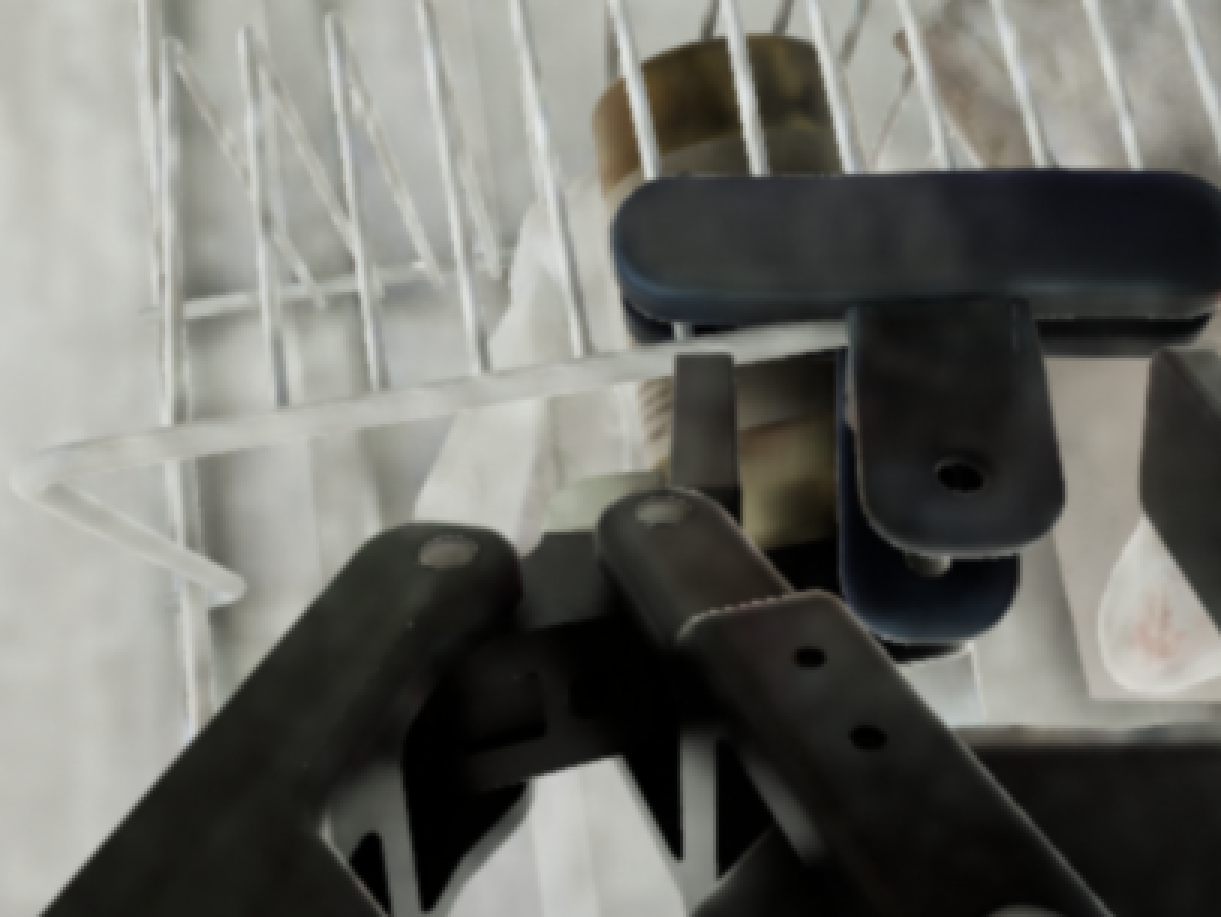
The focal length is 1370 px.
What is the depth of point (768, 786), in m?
0.087
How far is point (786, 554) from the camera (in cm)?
19.5
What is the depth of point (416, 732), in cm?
11.8
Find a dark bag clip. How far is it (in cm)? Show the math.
Position in the image: (924, 263)
Opposite edges: (929, 171), (929, 643)
Apparent size = 643 - 171 = 472 px
True size: about 6.3 cm
Distance from the camera = focal length * true size / apparent size = 1370 * 6.3 / 472 = 18.3 cm
